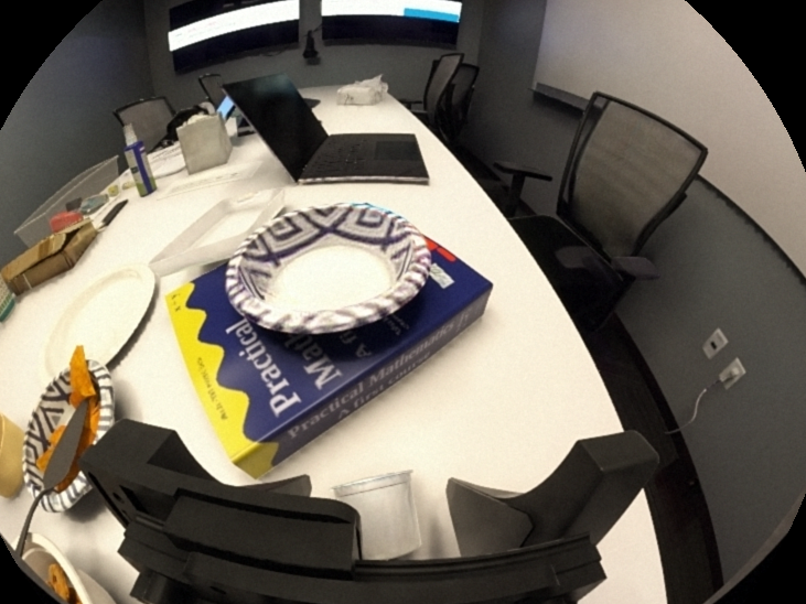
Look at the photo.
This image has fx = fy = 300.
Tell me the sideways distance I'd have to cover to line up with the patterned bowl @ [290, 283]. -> left 7.3 centimetres
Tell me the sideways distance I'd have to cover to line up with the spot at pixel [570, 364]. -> right 17.5 centimetres
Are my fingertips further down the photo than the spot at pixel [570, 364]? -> yes
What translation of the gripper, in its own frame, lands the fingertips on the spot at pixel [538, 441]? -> right 11.9 centimetres; down 2.3 centimetres; forward 4.8 centimetres
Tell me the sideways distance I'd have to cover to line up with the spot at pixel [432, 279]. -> right 4.3 centimetres
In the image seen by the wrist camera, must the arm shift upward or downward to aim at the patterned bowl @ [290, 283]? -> up
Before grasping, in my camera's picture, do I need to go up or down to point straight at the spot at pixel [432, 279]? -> up
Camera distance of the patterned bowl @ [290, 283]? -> approx. 23.4 centimetres
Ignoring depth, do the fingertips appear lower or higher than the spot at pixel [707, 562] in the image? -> higher
